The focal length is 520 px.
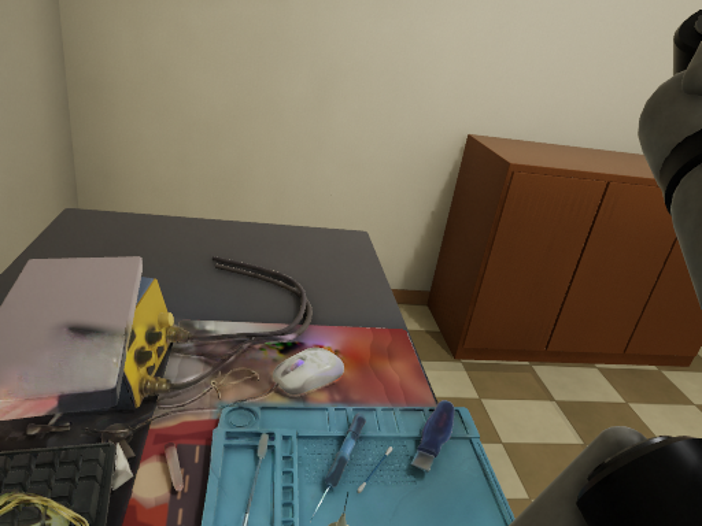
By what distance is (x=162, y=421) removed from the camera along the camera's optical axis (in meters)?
0.576

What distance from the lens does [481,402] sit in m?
1.859

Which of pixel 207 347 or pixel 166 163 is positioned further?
pixel 166 163

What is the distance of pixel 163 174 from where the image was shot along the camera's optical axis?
6.573 feet

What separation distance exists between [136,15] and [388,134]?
3.233ft

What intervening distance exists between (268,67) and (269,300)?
130.5 centimetres

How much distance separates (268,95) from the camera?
1.923m

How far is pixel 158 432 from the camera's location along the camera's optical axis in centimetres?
56.1

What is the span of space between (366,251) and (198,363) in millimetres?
487

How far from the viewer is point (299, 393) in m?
0.641

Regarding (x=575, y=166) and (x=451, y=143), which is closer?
(x=575, y=166)

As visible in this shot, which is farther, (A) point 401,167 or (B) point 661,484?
(A) point 401,167

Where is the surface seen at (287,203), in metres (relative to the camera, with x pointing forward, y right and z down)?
(2.126, -0.263, -0.246)

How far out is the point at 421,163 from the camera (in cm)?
212.7

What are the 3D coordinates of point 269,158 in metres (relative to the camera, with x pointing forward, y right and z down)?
(2.031, -0.321, -0.413)

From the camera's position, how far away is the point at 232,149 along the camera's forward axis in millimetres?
1996

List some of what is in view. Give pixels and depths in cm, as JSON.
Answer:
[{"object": "white mouse", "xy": [317, 362], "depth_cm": 66.4}, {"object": "flat pinkish-grey box", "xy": [76, 319], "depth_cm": 53.9}]

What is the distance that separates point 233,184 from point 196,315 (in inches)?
53.68
